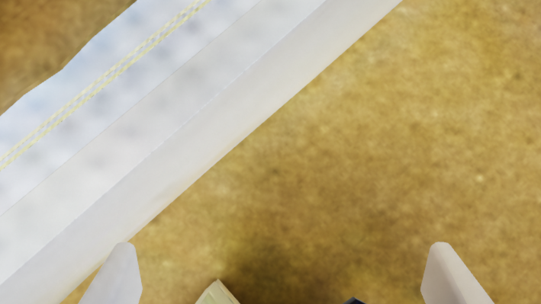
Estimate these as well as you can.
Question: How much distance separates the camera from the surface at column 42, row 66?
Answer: The surface at column 42, row 66 sits about 19.6cm away.

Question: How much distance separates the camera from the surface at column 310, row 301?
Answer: The surface at column 310, row 301 sits about 42.2cm away.

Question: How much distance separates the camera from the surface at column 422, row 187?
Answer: The surface at column 422, row 187 sits about 44.1cm away.

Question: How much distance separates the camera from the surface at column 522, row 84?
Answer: The surface at column 522, row 84 sits about 46.0cm away.

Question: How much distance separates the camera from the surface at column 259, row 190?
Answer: The surface at column 259, row 190 sits about 43.4cm away.

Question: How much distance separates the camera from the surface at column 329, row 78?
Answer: The surface at column 329, row 78 sits about 45.3cm away.

